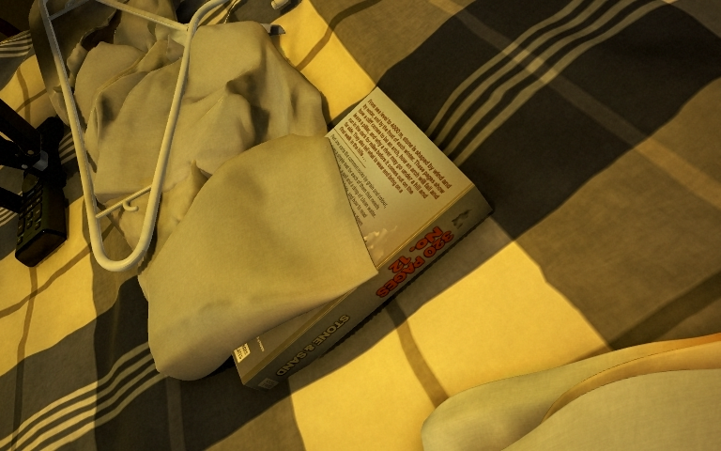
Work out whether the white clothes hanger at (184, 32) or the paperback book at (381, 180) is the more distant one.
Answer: Seen from the camera, of the white clothes hanger at (184, 32) and the paperback book at (381, 180) the further one is the white clothes hanger.
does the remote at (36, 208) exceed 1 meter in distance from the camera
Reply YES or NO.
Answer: NO
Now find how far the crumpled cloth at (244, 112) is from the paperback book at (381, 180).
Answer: A string stretched from the paperback book at (381, 180) to the crumpled cloth at (244, 112) would measure 0.131 meters.
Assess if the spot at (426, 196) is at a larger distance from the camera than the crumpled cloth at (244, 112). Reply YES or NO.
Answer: NO
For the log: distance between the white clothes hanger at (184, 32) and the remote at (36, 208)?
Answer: distance from the white clothes hanger at (184, 32) to the remote at (36, 208) is roughly 0.229 meters
